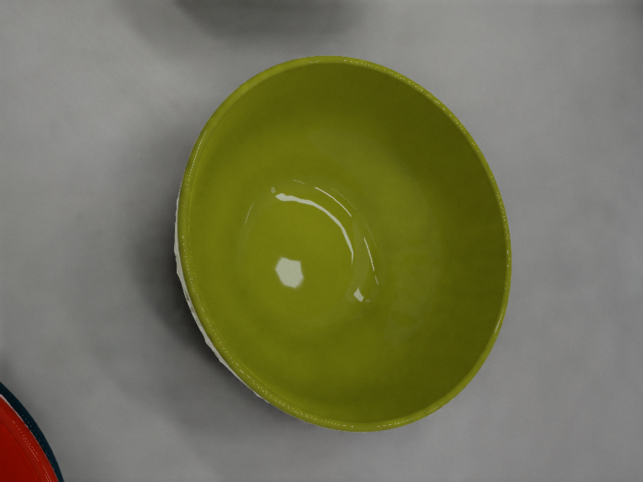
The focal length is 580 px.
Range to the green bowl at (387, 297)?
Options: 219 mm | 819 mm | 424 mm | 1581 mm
219 mm
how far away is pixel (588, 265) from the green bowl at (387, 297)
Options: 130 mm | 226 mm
130 mm
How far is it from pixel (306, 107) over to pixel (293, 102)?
7 mm
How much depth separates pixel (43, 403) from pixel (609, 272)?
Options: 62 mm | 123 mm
123 mm
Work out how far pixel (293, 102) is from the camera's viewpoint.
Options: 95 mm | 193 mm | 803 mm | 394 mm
193 mm
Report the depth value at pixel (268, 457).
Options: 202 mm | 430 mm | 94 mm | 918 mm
202 mm
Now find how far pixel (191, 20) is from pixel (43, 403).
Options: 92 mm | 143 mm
143 mm
